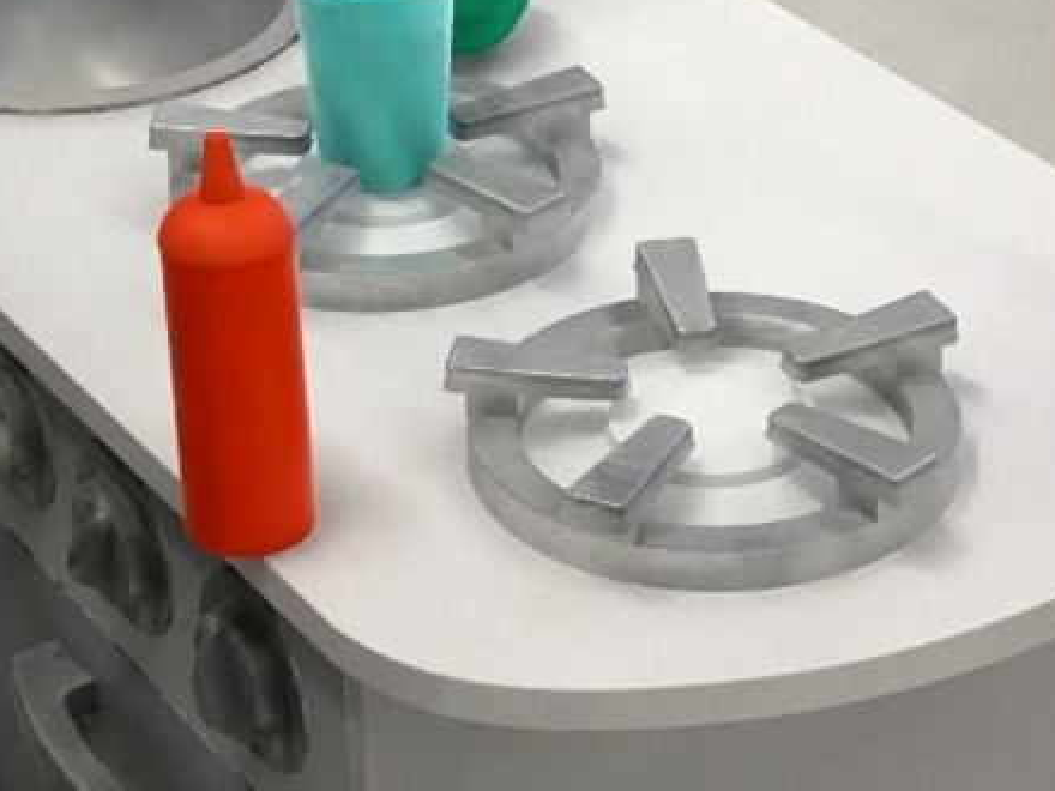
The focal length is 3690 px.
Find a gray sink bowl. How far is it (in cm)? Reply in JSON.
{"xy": [53, 8], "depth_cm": 132.2}
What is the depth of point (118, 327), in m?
1.06
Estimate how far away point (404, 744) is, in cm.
94.6
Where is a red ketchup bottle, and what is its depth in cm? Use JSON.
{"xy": [260, 444], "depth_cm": 93.7}
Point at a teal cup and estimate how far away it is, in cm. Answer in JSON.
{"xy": [351, 65], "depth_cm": 107.3}
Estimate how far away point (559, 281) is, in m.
1.07
